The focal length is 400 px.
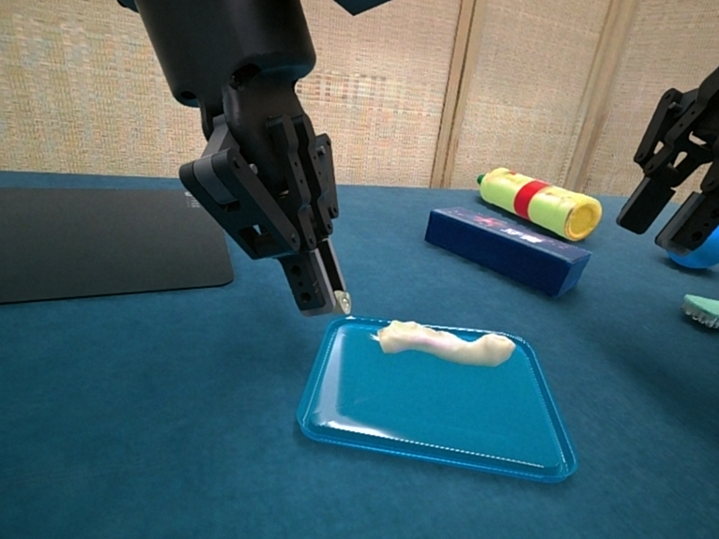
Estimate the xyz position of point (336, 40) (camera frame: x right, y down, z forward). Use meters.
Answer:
(-0.049, -0.485, 0.849)

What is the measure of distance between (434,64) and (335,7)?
25.3cm

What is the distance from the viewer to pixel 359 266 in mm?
388

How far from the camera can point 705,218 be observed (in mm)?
242

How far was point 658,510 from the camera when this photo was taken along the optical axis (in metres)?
0.181

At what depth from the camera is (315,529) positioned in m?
0.156

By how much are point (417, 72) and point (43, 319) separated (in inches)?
35.00

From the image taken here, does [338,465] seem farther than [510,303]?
No

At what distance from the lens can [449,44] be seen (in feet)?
3.010

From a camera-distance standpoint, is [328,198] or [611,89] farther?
[611,89]

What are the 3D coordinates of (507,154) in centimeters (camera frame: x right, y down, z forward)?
(41.2, -32.2, 111.7)

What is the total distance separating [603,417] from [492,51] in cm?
97.5

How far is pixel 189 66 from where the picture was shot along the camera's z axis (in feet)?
0.568

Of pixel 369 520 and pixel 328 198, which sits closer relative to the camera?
pixel 369 520

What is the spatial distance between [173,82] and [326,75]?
764mm

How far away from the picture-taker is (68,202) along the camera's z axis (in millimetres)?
452

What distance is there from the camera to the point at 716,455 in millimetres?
215
